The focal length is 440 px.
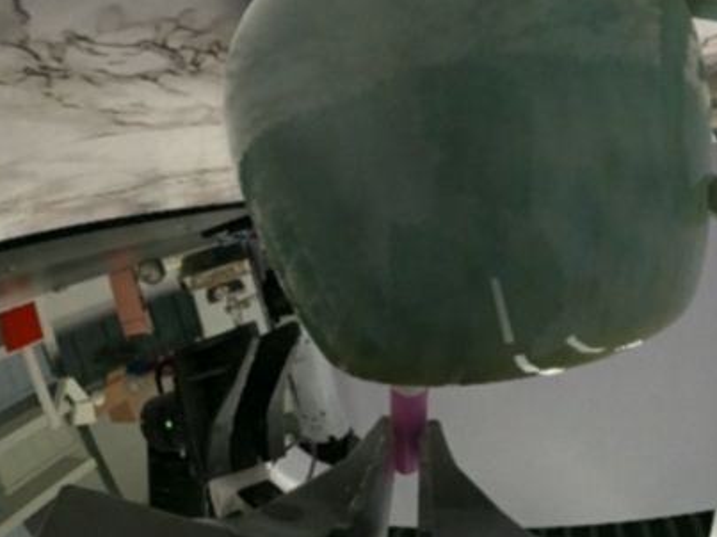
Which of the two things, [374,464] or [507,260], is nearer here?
[507,260]

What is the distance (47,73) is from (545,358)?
0.410 feet

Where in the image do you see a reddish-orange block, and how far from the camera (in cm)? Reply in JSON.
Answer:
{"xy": [136, 319], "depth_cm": 83.0}

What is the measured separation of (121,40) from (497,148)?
0.301ft

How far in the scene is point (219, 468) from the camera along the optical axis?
28.9 cm

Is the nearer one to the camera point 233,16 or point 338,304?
point 338,304

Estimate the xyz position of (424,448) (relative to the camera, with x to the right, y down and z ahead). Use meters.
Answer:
(0.016, 0.047, 0.107)

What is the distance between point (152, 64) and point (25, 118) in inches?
1.63

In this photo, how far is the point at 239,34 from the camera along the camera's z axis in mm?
69

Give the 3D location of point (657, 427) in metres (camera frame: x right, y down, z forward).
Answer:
(0.680, 0.356, 0.790)

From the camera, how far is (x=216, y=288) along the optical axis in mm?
1114

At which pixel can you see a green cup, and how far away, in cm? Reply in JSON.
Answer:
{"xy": [484, 144], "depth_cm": 5.0}

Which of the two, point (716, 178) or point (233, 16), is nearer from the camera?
point (716, 178)

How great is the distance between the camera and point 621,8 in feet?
0.146

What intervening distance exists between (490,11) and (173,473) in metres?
0.403

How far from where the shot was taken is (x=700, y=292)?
0.716m

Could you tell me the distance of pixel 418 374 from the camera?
0.067m

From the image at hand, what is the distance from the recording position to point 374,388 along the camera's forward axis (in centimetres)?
104.7

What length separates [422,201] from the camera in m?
0.055
